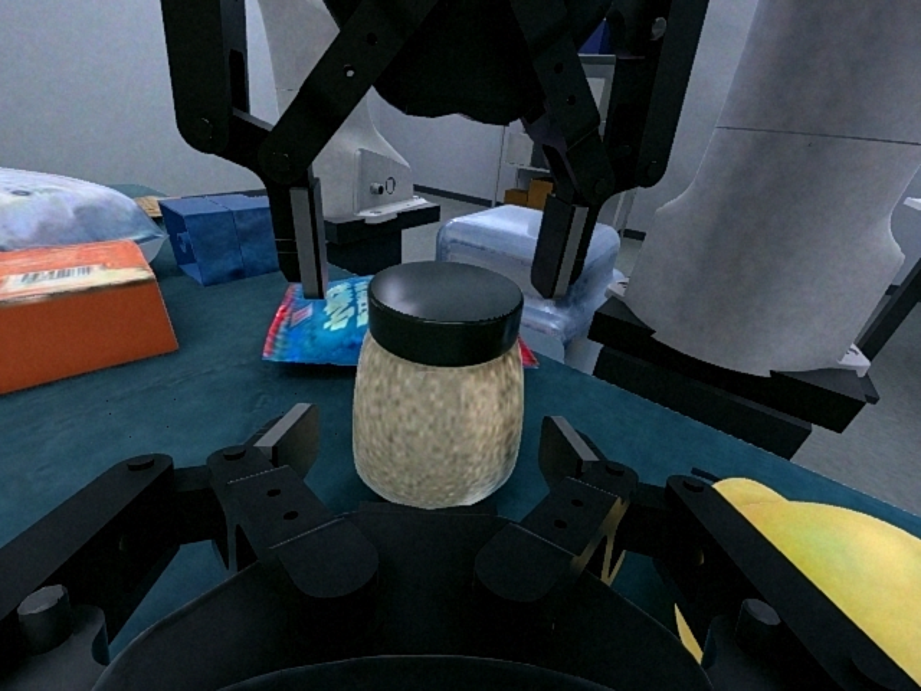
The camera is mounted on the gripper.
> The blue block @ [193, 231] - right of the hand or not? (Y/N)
N
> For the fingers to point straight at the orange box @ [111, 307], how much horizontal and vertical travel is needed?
left: 0.189m and up: 0.040m
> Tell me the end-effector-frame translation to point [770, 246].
right: 0.205m, up: 0.075m and forward: 0.086m
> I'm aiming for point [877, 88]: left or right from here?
right
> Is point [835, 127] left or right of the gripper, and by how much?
right: 0.212m
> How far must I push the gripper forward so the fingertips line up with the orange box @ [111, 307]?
0.090m
